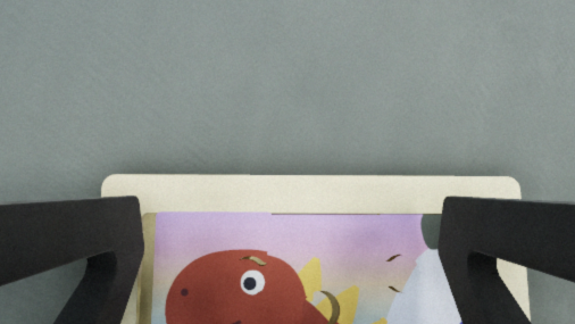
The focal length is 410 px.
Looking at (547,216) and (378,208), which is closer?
(547,216)

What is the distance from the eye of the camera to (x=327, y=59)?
0.118 metres

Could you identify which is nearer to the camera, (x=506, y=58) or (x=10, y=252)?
(x=10, y=252)

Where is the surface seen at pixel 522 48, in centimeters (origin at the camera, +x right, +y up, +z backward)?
(7.0, 3.4, -12.1)

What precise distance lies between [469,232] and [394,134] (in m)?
0.044

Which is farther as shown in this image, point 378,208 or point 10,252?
point 378,208

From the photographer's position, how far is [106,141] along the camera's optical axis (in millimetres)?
113

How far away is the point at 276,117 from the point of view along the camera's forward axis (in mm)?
116

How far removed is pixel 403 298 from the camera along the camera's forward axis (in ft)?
0.343

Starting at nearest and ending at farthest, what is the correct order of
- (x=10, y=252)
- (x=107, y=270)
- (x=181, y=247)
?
(x=10, y=252)
(x=107, y=270)
(x=181, y=247)

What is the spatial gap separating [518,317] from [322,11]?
0.091 metres

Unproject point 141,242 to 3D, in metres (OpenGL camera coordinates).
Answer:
(-0.033, -0.018, -0.093)

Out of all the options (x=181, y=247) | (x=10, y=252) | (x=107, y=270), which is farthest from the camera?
(x=181, y=247)

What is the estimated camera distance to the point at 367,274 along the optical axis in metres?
0.105

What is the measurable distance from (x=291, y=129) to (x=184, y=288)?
5.0cm

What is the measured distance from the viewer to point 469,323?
78 mm

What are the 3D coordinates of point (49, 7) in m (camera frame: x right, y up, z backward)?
(-0.068, 0.044, -0.117)

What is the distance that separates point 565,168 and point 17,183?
0.152m

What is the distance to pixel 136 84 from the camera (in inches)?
4.54

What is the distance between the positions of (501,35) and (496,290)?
3.16 inches

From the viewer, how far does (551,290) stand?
0.112 metres

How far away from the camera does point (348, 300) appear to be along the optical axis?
0.104 metres

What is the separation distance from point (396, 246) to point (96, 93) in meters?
0.092
